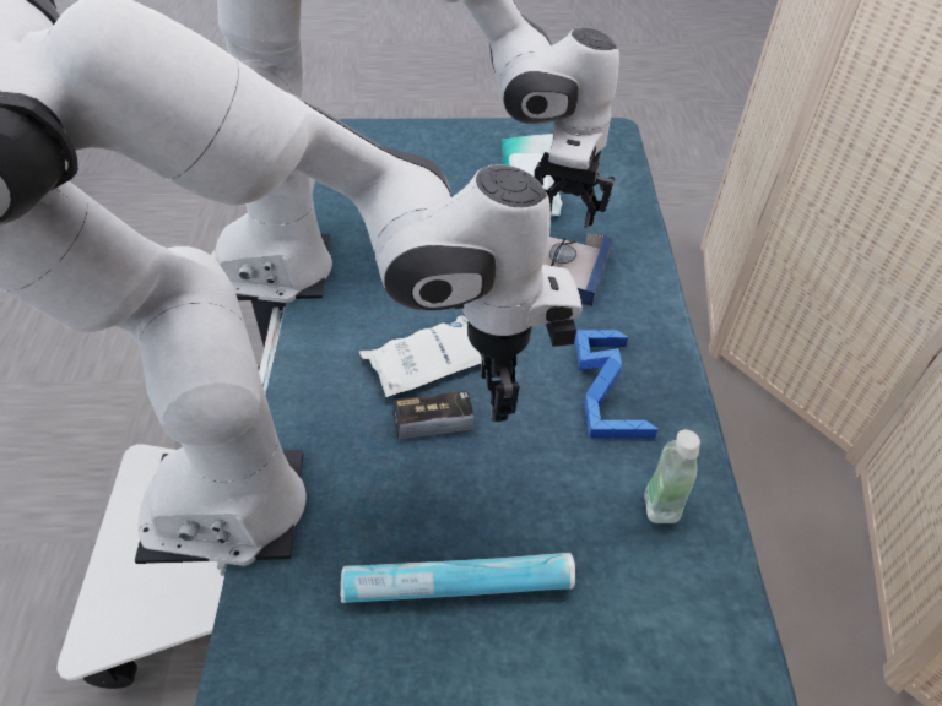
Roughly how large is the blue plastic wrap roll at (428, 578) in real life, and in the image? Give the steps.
Real span ~ 29.4 cm
Opposite edges: (341, 584), (575, 570)
Span in the image = sqrt((575 - 341)**2 + (584 - 570)**2) = 234 px
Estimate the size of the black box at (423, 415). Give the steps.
Real span ~ 11.9 cm
Opposite edges: (393, 419), (472, 409)
Span in the image = sqrt((472 - 393)**2 + (419 - 409)**2) = 80 px
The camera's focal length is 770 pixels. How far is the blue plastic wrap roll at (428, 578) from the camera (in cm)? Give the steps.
Distance = focal length * real span / span in the image = 770 * 29.4 / 234 = 96.7 cm
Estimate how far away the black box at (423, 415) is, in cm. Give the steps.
Distance = focal length * real span / span in the image = 770 * 11.9 / 80 = 114.5 cm
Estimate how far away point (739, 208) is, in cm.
216.3
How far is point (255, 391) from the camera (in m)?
0.78
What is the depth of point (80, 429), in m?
2.07
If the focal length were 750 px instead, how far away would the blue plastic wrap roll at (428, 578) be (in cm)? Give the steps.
Distance = focal length * real span / span in the image = 750 * 29.4 / 234 = 94.2 cm
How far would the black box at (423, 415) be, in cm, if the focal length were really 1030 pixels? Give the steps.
Distance = focal length * real span / span in the image = 1030 * 11.9 / 80 = 153.2 cm
